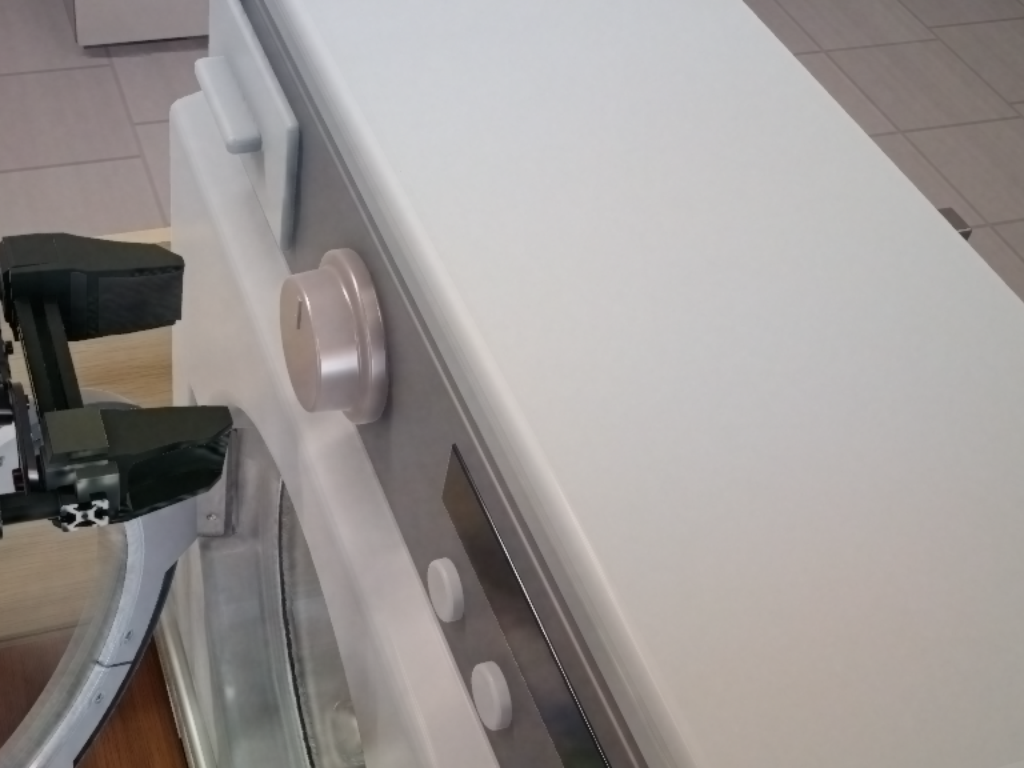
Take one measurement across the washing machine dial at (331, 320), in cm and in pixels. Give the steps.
Real size ≈ 4.5 cm
Endpoints: (322, 258), (345, 415)
Size in pixels = sqrt((345 - 322)^2 + (415 - 258)^2) = 159 px
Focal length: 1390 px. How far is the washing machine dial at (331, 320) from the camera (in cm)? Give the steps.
Depth = focal length * real size / size in pixels = 1390 * 4.5 / 159 = 39.3 cm
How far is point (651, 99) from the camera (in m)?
0.39
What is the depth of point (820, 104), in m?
0.40
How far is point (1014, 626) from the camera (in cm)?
27.0
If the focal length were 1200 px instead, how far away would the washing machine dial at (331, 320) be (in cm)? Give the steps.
Depth = focal length * real size / size in pixels = 1200 * 4.5 / 159 = 34.0 cm
